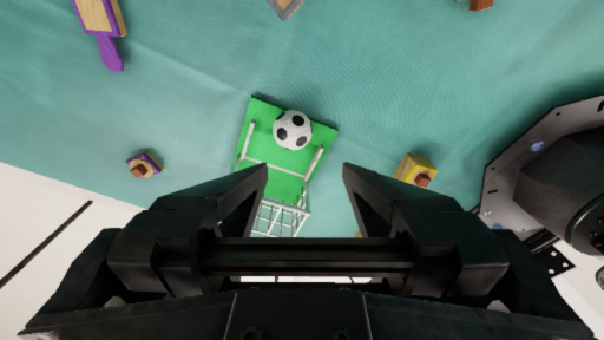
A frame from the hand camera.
Operator: Does the football at [295, 129] appear on the left or right relative to the tool tip?
Robot: Left.
Operator: Sideways adjustment for the purple-trimmed wooden block at [106, 13]?
Robot: Left: 180 mm.
Operator: Does pixel [602, 34] lie closer than 160 mm to the tips of the claw? Write 1 for yes and 0 for no.
Robot: 0
Operator: Need the left-right offset of pixel [336, 14] wrt the fingertips.
Robot: Right: 28 mm.
